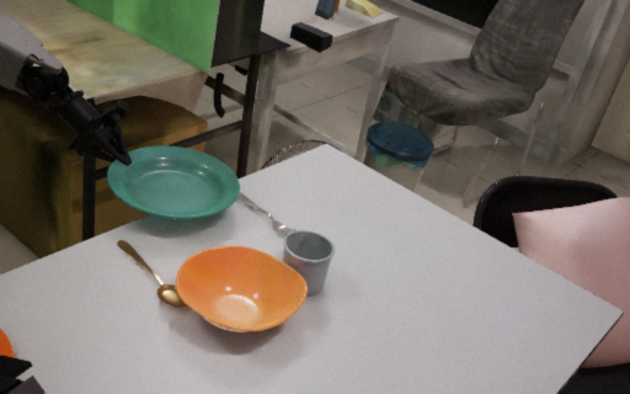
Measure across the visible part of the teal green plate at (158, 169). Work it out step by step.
True span ≈ 24.7 cm
Opposite edges: (107, 176), (239, 188)
Span in the image = √((239 − 107)² + (188 − 176)²) = 133 px
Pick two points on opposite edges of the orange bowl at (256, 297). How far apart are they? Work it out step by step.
True span ≈ 19.9 cm
Opposite edges: (184, 261), (292, 315)
Span in the image = √((292 − 184)² + (315 − 261)²) = 121 px
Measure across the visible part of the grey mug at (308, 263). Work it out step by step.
True span ≈ 7.9 cm
Opposite edges: (283, 256), (328, 269)
Span in the image = √((328 − 283)² + (269 − 256)²) = 47 px
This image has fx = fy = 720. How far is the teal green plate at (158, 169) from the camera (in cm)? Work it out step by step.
Distance from the camera = focal length × true span / span in the image = 720 × 24.7 / 133 = 133.7 cm
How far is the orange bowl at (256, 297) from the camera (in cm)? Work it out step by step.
Distance from the camera = focal length × true span / span in the image = 720 × 19.9 / 121 = 118.4 cm
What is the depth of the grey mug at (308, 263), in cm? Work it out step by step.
Distance from the camera = focal length × true span / span in the image = 720 × 7.9 / 47 = 121.0 cm
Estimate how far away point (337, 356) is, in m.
1.131
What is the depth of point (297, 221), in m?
1.428
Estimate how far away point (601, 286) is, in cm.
168.8
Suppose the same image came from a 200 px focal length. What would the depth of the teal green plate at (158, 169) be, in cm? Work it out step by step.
Distance from the camera = focal length × true span / span in the image = 200 × 24.7 / 133 = 37.1 cm
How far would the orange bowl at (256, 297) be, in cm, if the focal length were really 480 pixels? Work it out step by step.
Distance from the camera = focal length × true span / span in the image = 480 × 19.9 / 121 = 78.9 cm
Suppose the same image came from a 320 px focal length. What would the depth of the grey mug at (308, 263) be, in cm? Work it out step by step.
Distance from the camera = focal length × true span / span in the image = 320 × 7.9 / 47 = 53.8 cm
